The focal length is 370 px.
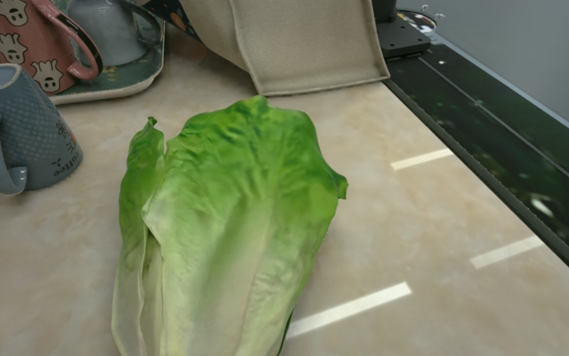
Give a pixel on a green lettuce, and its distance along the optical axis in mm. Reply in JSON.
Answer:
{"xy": [188, 225], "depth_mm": 183}

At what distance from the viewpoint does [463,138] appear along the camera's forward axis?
356 millimetres

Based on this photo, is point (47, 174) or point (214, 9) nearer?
point (47, 174)

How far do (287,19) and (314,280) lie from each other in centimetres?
25.9

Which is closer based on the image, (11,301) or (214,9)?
(11,301)

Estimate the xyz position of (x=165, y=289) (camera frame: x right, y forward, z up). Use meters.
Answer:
(-0.055, 0.169, -0.051)

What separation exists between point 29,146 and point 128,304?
19.5 centimetres

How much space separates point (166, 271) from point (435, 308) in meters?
0.17

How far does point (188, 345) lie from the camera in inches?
6.21

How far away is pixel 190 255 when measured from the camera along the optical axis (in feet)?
0.57

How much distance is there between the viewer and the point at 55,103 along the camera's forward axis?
40.4 cm

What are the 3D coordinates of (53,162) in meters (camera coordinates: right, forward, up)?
(-0.195, 0.310, 0.013)

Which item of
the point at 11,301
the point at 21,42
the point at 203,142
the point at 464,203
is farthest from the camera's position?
the point at 21,42

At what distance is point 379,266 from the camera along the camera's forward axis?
0.26 metres

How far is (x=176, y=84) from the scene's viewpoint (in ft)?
1.43

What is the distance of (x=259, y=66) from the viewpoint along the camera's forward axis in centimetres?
39.2

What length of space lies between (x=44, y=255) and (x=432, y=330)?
27.5 cm

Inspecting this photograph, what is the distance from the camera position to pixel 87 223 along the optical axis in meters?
0.29
